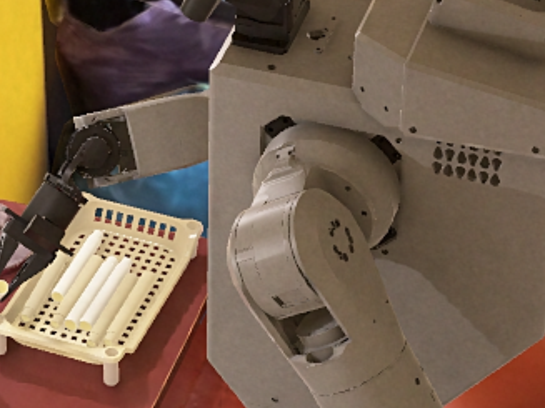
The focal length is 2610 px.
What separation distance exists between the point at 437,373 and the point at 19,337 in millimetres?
692

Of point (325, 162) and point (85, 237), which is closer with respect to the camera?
point (325, 162)

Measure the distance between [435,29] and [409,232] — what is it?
252 millimetres

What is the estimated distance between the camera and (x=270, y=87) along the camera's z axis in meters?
2.734

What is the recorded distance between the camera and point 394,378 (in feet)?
8.841

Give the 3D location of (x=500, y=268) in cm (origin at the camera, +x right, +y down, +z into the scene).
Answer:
(24.3, 6.9, 279.0)

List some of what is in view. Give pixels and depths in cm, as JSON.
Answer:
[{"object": "cream rod", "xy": [115, 302], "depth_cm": 345.5}]

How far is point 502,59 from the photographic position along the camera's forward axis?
2641 millimetres

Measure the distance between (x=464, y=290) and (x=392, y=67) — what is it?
0.311 m

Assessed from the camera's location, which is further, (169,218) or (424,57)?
(169,218)

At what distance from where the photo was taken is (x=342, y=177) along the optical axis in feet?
8.886

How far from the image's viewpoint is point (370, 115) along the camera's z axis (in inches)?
106.97

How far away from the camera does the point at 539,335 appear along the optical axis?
283.2 centimetres

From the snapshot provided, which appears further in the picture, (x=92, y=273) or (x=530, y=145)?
(x=92, y=273)

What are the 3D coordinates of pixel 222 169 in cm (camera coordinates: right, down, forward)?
(-5.4, -3.8, 282.2)

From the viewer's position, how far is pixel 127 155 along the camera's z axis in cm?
324.8

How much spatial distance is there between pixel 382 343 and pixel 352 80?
27.8 cm

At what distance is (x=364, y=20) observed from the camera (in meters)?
2.691
